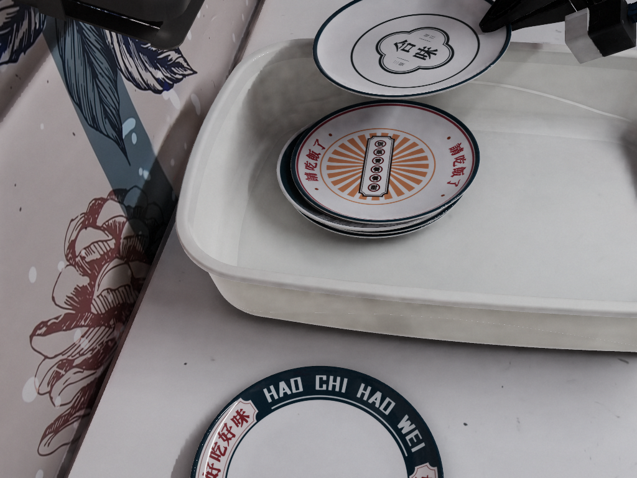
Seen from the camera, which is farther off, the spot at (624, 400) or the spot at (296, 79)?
spot at (296, 79)
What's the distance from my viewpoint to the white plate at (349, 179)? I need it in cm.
69.4
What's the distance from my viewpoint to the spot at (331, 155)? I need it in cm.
72.0
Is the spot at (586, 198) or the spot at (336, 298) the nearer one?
spot at (336, 298)
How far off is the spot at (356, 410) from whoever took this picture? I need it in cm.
55.6
